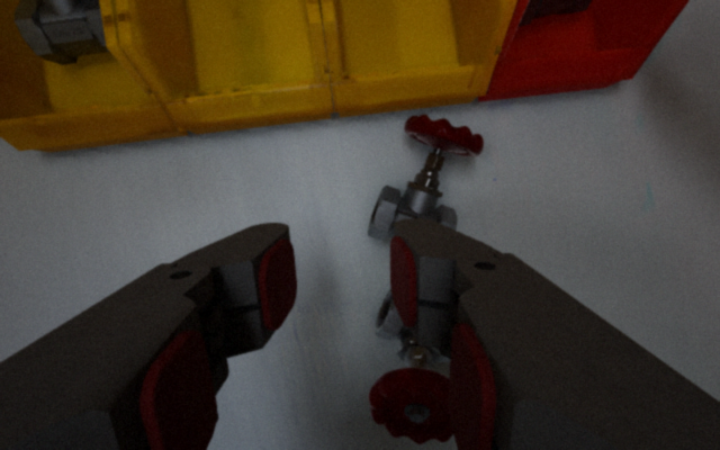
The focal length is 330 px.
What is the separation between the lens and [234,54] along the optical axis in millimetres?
276

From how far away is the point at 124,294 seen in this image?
0.087 metres

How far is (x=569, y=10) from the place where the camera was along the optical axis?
0.876 ft

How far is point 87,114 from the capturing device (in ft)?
0.774

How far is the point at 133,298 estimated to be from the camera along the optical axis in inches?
3.32

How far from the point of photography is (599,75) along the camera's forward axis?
26.4 cm

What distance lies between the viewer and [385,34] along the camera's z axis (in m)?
0.281

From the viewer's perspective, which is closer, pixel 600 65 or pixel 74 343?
pixel 74 343

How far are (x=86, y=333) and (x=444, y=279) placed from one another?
0.093m

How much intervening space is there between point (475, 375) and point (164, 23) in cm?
29.3

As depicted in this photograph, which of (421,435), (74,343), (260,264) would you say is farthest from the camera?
(421,435)

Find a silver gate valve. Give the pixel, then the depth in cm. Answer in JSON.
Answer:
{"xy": [380, 225], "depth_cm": 25.2}

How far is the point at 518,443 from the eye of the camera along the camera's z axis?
0.054m

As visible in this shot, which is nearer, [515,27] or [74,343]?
[74,343]

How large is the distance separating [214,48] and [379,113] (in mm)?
147

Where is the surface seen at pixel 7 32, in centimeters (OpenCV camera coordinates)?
(-26.1, -14.3, 24.6)

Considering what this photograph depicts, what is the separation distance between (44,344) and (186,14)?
0.966 ft

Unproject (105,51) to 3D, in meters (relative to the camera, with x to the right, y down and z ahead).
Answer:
(-0.195, -0.133, 0.255)
